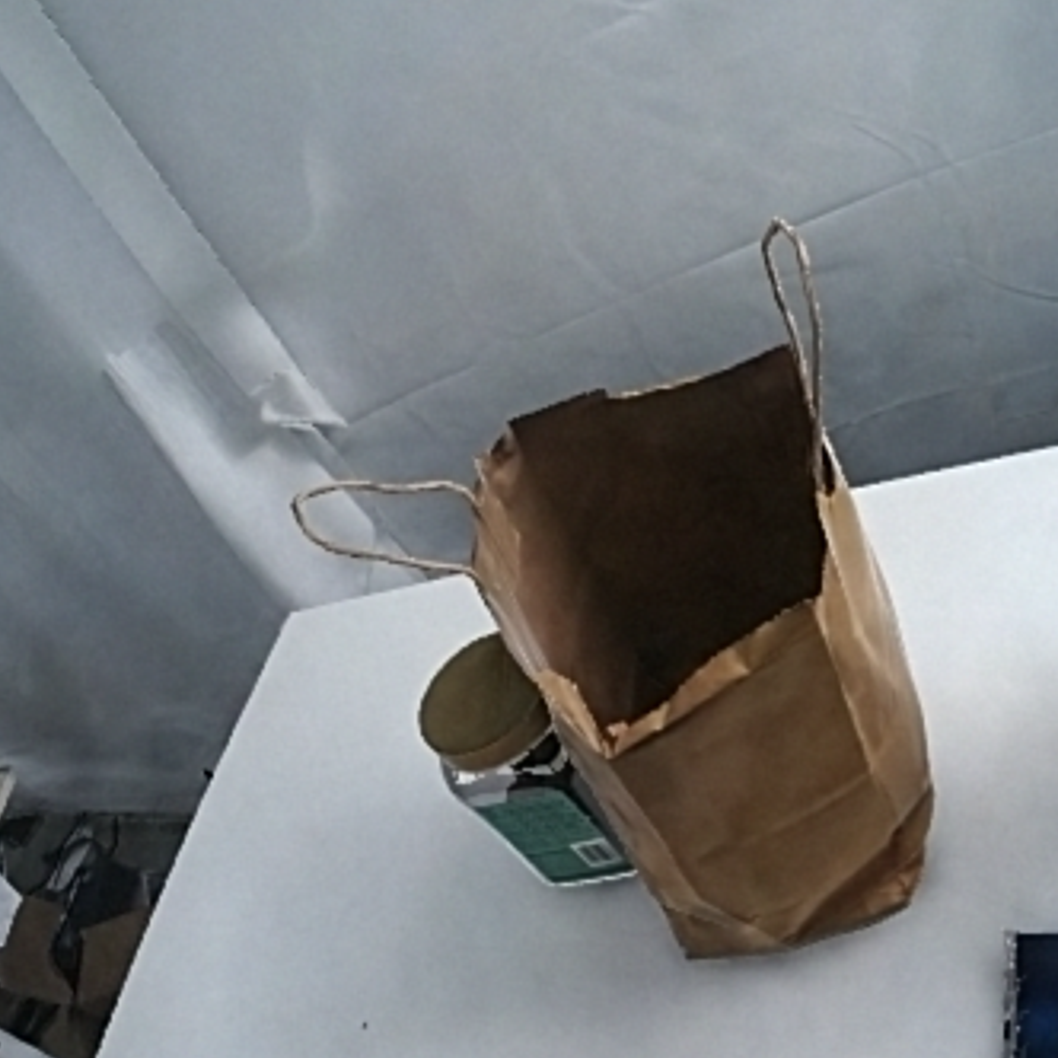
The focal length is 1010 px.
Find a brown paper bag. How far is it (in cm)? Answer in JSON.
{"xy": [760, 715], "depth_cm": 39.8}
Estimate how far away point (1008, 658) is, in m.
0.619
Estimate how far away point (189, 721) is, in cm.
139.7
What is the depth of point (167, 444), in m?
1.019
